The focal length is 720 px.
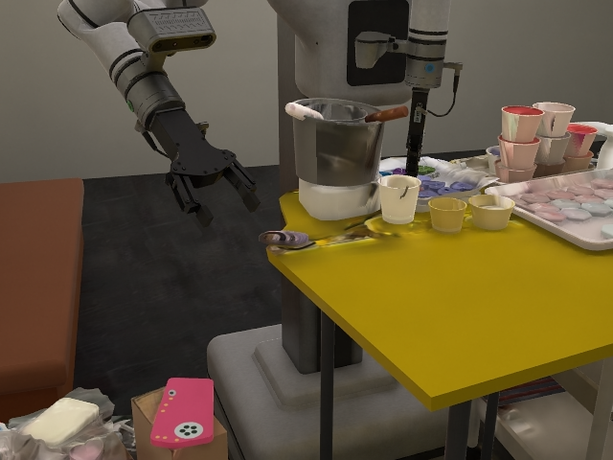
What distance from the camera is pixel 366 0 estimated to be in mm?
1257

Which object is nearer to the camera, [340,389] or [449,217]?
[449,217]

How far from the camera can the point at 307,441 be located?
1586mm

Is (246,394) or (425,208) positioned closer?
(425,208)

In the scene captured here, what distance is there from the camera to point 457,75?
108.4 cm

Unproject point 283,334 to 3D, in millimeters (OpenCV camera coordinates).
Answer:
(-57, 268, 1832)

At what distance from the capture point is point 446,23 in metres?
1.050

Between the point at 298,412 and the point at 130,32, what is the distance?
1101 mm

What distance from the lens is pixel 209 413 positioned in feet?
3.482

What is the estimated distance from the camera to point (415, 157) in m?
1.116

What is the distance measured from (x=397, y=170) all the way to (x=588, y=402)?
26.29 inches

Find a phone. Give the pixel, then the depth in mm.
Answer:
(190,402), 1085 mm

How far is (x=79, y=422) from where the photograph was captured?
1.260 metres

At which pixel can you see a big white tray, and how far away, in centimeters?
(588, 236), 103.4 centimeters

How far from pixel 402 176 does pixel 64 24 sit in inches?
20.67

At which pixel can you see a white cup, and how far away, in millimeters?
[394,189], 1054 millimeters

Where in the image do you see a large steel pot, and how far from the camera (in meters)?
[316,147], 1.067 meters

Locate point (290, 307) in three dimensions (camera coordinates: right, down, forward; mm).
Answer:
(-38, 187, 1742)

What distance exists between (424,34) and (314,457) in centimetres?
96.5

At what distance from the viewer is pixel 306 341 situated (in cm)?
170.7

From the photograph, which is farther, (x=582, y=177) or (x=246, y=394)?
(x=246, y=394)
